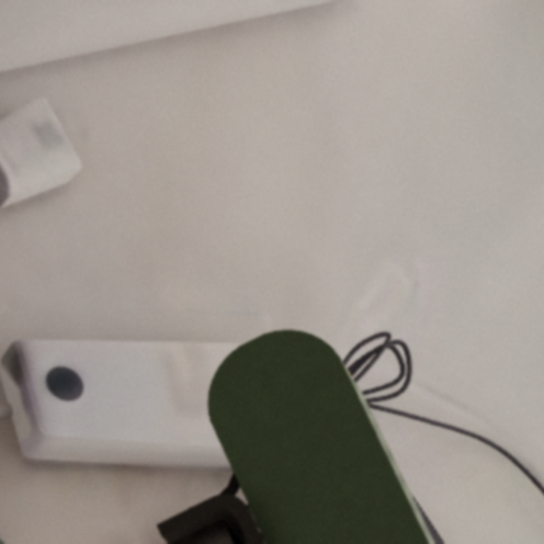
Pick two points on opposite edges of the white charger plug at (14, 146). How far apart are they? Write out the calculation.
Real size ≈ 4.5 cm
Edge pixels: (0, 121), (40, 193)
Apparent size = √((40 - 0)² + (193 - 121)²) = 82 px
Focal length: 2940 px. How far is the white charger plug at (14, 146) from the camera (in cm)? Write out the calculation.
Distance = focal length · real size / apparent size = 2940 · 4.5 / 82 = 161.3 cm
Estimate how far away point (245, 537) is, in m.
0.840
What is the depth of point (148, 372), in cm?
157.1
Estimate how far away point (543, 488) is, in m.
1.674
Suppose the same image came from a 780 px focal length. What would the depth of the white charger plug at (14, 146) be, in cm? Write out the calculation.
Distance = focal length · real size / apparent size = 780 · 4.5 / 82 = 42.8 cm
